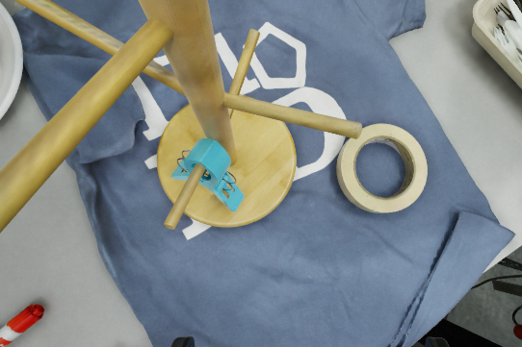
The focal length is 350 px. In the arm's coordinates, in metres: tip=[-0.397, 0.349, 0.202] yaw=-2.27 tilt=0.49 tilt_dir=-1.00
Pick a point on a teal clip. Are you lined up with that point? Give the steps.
Teal clip: at (220, 165)
Where the gripper would land: (270, 263)
Error right in the image ≈ -0.052 m
Error up in the image ≈ 0.094 m
Image right, in the arm's axes = (cos(yaw), sin(yaw)) = (cos(-2.27), sin(-2.27)) = (-0.644, -0.765)
Image up, in the arm's axes = (-sin(yaw), cos(yaw)) = (0.765, -0.644)
Move = error right * image right + error up * image up = -0.052 * (-0.644, -0.765) + 0.094 * (0.765, -0.644) = (0.105, -0.021) m
New position = tip + move = (-0.397, 0.349) + (0.105, -0.021) = (-0.292, 0.328) m
Length of the move = sqrt(0.105^2 + (-0.021)^2) = 0.107 m
Lined up (within 0.02 m)? 0.107 >= 0.02, so no
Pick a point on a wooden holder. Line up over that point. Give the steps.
Wooden holder: at (251, 137)
Where the gripper would land: (270, 263)
Error right in the image ≈ -0.025 m
Error up in the image ≈ 0.151 m
Image right, in the arm's axes = (cos(yaw), sin(yaw)) = (cos(-2.27), sin(-2.27)) = (-0.644, -0.765)
Image up, in the arm's axes = (-sin(yaw), cos(yaw)) = (0.765, -0.644)
Move = error right * image right + error up * image up = -0.025 * (-0.644, -0.765) + 0.151 * (0.765, -0.644) = (0.132, -0.078) m
New position = tip + move = (-0.397, 0.349) + (0.132, -0.078) = (-0.265, 0.271) m
Length of the move = sqrt(0.132^2 + (-0.078)^2) = 0.153 m
Lined up before moving (within 0.02 m)? 0.153 >= 0.02, so no
